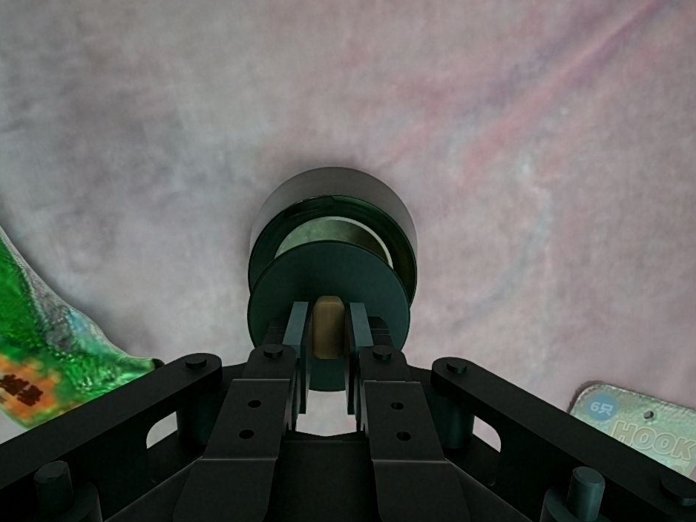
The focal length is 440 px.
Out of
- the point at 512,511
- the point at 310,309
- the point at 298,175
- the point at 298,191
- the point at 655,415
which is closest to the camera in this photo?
the point at 512,511

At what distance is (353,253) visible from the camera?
0.16m

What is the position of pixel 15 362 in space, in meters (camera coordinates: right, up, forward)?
(-0.173, -0.053, 0.227)

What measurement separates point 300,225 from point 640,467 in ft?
0.52

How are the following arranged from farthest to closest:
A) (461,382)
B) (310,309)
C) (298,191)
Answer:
(298,191) > (310,309) > (461,382)

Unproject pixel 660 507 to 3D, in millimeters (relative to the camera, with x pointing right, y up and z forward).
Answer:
(49, -39, 69)

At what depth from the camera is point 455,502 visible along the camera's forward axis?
0.195ft

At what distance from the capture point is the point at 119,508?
0.09 metres

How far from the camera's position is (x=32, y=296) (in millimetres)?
228

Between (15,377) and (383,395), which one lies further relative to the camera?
(15,377)

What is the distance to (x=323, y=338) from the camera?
0.504 feet

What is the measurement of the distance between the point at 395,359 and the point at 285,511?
2.08 inches

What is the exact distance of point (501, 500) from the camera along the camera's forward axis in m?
0.07

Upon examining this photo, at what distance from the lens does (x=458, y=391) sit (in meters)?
0.10

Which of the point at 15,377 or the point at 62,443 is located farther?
the point at 15,377

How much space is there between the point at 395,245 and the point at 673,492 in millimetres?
148

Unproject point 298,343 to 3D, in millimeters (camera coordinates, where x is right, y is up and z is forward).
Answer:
(-14, -23, 122)

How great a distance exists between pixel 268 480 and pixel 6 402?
25.7cm

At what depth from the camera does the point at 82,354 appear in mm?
239

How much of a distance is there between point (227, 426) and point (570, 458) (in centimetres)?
6.2

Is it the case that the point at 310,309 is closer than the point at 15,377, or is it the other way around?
the point at 310,309

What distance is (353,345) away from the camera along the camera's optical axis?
12.2 centimetres

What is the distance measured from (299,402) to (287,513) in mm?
56
